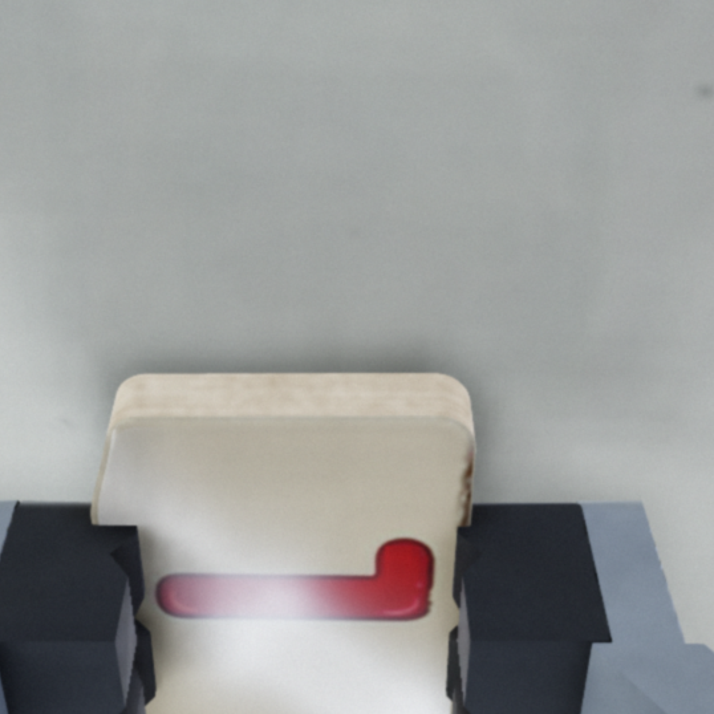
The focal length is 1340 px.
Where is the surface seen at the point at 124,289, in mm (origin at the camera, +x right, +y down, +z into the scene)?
(-19, -5, 111)

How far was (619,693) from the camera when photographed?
0.285ft

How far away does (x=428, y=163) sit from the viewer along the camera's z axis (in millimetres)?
105

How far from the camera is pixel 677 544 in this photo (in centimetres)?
12.8

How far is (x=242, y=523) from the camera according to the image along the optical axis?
0.098m

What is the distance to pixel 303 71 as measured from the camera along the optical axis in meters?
0.101

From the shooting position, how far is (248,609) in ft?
0.338

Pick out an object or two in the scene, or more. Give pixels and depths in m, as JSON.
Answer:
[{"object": "number tile", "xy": [254, 497], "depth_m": 0.097}]

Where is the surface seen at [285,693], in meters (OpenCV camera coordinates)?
(-0.006, 0.028, 0.108)

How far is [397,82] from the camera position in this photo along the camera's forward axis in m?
0.102

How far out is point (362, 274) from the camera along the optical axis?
0.362 ft
